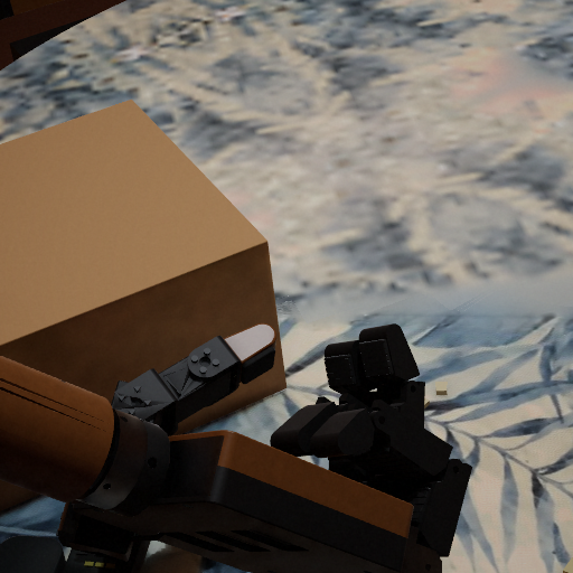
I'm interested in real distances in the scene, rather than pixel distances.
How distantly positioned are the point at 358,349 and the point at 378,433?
11.4 centimetres

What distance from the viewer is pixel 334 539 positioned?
0.688m

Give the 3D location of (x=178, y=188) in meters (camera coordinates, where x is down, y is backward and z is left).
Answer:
(-0.065, -0.988, 0.071)

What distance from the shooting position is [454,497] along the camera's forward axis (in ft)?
2.448

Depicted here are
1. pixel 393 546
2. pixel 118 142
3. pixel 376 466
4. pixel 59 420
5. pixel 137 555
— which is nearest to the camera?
pixel 59 420

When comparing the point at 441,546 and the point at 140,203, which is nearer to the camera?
the point at 441,546

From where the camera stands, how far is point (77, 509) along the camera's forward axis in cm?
74.0

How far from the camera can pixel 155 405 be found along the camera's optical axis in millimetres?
796

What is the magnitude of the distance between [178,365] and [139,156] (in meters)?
0.249

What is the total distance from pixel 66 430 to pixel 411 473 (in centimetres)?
18.4

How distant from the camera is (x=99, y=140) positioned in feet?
3.433

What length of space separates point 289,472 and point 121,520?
110mm

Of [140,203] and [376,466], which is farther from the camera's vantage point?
[140,203]

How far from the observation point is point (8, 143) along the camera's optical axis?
41.52 inches

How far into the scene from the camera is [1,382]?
0.639 m

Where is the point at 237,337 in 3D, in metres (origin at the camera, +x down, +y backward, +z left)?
(0.028, -0.831, 0.027)

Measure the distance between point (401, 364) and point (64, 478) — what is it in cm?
23.0

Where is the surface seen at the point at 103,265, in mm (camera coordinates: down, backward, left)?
(-13, -927, 113)

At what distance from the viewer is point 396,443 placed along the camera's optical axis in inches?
28.76

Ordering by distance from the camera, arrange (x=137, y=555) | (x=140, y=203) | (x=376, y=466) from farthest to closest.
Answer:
(x=140, y=203) → (x=137, y=555) → (x=376, y=466)

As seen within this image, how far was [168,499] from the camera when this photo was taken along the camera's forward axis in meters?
0.677

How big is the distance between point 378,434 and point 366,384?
10.8 cm
